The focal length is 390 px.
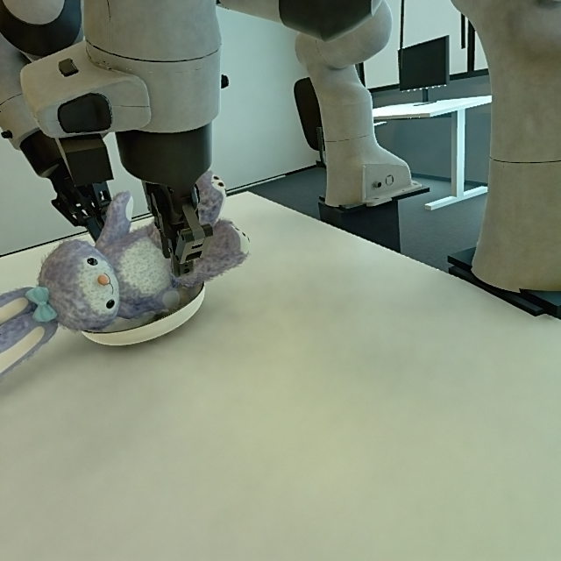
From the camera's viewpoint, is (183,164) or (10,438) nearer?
(183,164)

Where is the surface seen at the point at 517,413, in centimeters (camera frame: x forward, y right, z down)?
(30.7, 18.6, 10.4)

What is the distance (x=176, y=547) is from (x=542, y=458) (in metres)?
0.256

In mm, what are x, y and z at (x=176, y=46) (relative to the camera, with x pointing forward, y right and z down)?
(233, -62, -140)

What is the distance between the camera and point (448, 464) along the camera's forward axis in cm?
27.8

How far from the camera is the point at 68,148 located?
24.4 cm

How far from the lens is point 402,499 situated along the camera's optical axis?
261mm

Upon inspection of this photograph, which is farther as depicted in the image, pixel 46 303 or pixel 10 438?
pixel 46 303

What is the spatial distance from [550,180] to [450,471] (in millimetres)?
300

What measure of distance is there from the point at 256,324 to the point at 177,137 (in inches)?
10.91

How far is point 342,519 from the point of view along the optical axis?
25.6 centimetres

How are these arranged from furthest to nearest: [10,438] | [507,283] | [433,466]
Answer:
[507,283]
[10,438]
[433,466]

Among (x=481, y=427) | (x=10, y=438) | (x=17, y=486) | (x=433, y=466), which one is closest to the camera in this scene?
(x=433, y=466)

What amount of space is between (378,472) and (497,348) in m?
0.185

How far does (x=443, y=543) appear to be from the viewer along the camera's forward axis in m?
0.233

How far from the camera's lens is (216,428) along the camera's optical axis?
13.81 inches

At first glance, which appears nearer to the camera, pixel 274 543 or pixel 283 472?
pixel 274 543

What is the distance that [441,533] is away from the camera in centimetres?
23.8

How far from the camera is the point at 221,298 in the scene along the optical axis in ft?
1.942

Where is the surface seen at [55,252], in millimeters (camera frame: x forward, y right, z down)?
(471, -272, -33)

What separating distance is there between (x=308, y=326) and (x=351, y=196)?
0.471 m

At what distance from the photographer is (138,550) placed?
26.2 cm

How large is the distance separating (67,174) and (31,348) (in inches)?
10.31
